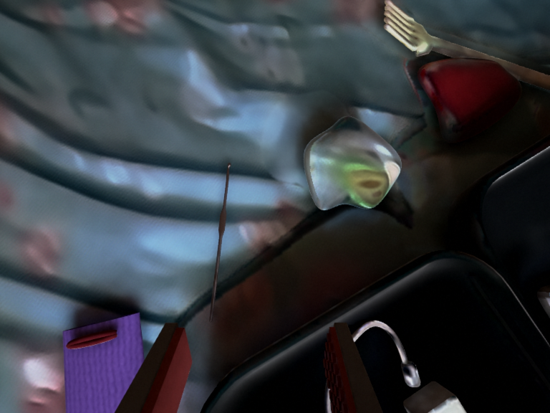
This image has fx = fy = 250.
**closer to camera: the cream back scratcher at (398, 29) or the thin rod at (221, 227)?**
The thin rod, by the look of it.

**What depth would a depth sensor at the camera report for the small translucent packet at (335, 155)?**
Close to 210 mm.

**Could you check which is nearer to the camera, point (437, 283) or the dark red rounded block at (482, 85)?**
Pretty sure it's point (437, 283).

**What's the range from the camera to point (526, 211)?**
I'd estimate 204 mm.

